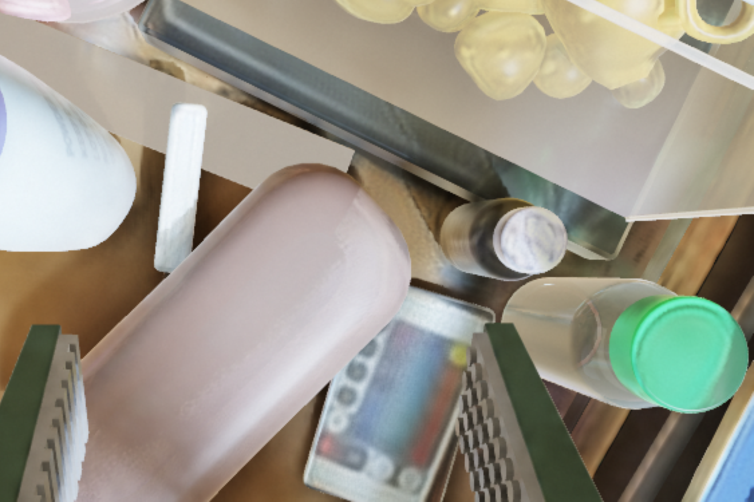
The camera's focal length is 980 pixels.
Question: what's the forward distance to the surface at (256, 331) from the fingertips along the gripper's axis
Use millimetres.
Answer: 134 millimetres

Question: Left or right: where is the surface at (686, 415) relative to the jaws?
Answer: right

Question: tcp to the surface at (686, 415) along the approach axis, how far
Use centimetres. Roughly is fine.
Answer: 12 centimetres

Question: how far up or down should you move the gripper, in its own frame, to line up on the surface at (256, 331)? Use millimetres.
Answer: 99 millimetres down

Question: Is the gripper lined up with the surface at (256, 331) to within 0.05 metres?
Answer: no

